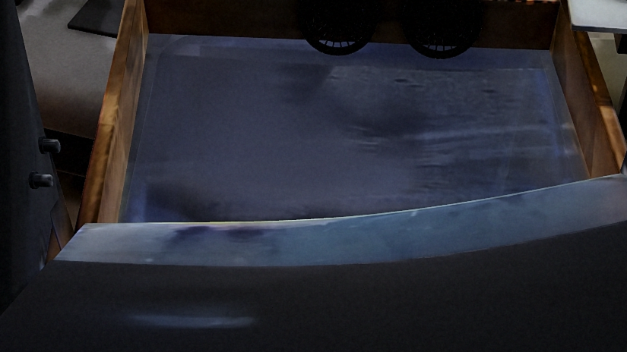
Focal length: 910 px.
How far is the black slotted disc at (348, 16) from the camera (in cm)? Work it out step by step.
Actual size ~ 9.9 cm
Endpoints: (298, 16), (377, 16)
Size in the image = 377 - 298 = 79 px
Depth = focal length * actual size / size in the image = 910 * 9.9 / 79 = 114.0 cm
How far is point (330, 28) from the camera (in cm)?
116.7
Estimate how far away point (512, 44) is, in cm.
116.4
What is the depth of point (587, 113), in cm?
101.9
